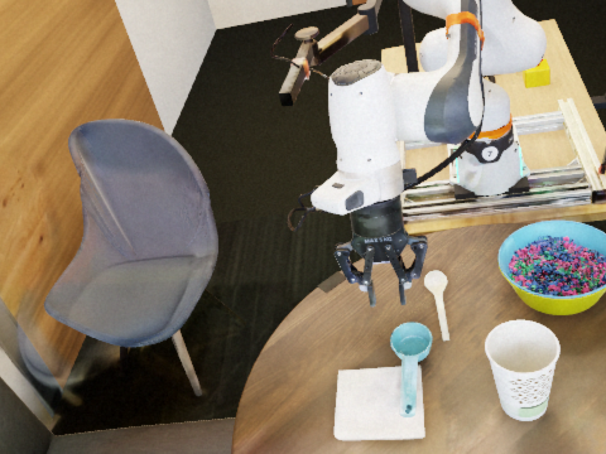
In three-dimensional space, how far apart are the white paper towel at column 376, row 419 and the surface at column 586, row 167?
(1) 1.900m
(2) 0.937m
=> 2
Range to the bowl at column 582, row 233?
(1) 2.783m
(2) 1.686m
(3) 1.021m
=> 3
Can you tell how far the blue scoop at column 413, row 336 is from the camera?
(1) 4.642m
(2) 0.995m
(3) 0.461m
(4) 2.150m
=> 2
